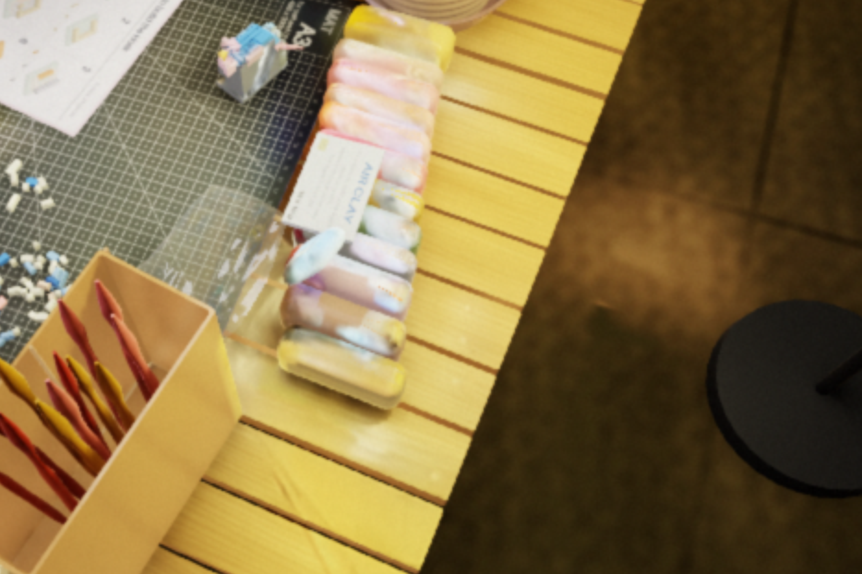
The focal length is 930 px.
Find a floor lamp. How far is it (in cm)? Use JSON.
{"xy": [814, 370], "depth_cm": 84.1}
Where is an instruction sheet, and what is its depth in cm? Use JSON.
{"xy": [2, 19], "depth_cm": 70.0}
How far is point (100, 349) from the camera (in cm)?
50.1
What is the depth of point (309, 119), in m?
0.654
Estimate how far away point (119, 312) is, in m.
0.423
